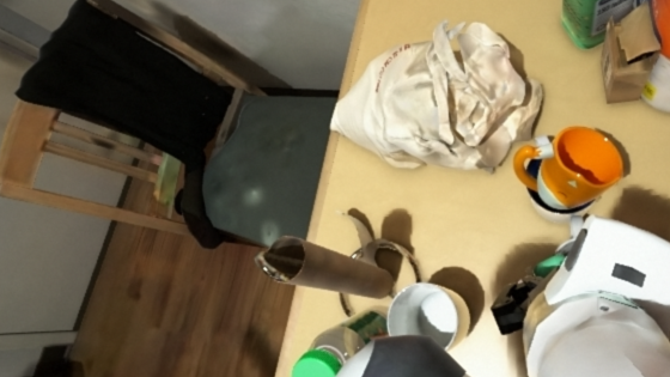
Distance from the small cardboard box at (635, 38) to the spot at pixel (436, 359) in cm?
49.7
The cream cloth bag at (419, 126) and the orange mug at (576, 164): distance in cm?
21.6
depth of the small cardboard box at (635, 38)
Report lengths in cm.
48.0
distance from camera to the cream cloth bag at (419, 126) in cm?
59.7
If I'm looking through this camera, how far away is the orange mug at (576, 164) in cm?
52.5
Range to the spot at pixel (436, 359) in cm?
23.7
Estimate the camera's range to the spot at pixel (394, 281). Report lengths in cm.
68.7
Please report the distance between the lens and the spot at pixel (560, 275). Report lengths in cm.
28.5
